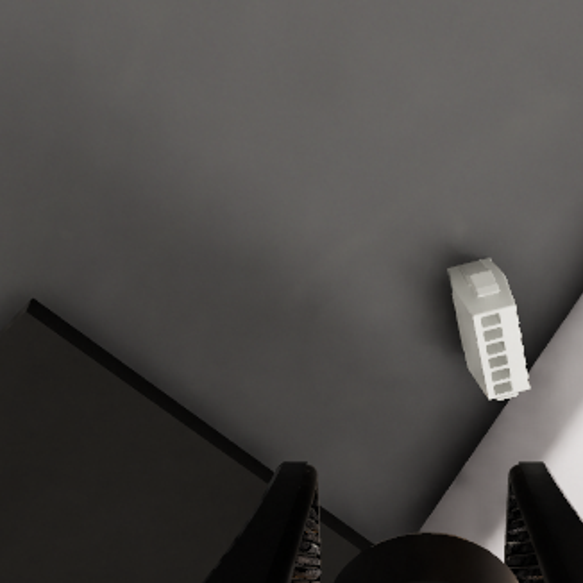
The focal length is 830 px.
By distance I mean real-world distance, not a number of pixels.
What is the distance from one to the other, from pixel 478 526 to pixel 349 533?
0.126 feet

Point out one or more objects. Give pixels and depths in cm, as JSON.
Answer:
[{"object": "white terminal block", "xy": [481, 281], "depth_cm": 18.1}]

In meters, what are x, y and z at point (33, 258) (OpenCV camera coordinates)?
(-0.056, -0.008, 0.192)

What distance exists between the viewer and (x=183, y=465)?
0.211m

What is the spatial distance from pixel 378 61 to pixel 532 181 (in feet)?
0.157

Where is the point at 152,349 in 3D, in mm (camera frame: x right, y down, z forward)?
(-32, 13, 204)

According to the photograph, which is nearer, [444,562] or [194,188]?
[444,562]

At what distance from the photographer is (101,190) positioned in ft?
0.609

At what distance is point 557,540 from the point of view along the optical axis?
11.7cm

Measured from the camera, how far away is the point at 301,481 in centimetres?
13.7

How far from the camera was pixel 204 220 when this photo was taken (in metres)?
0.190

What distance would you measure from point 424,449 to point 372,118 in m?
0.091

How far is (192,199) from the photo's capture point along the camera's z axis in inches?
7.39

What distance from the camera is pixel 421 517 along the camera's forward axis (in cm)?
23.2

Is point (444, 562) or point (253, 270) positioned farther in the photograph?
point (253, 270)

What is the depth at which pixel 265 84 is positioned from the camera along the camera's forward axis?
0.580 feet

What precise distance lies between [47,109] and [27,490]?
0.298 ft
